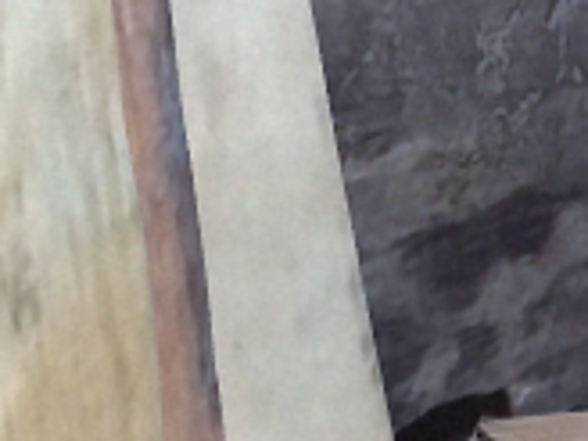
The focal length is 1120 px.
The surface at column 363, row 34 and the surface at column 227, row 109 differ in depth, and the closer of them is the surface at column 227, row 109.
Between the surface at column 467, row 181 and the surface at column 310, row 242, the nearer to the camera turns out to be the surface at column 310, row 242.
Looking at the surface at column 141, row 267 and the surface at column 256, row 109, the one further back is the surface at column 256, row 109.
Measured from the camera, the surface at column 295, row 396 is two hundred seventy-nine millimetres away.
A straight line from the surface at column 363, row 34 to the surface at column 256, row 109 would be seventy-eight millimetres long.
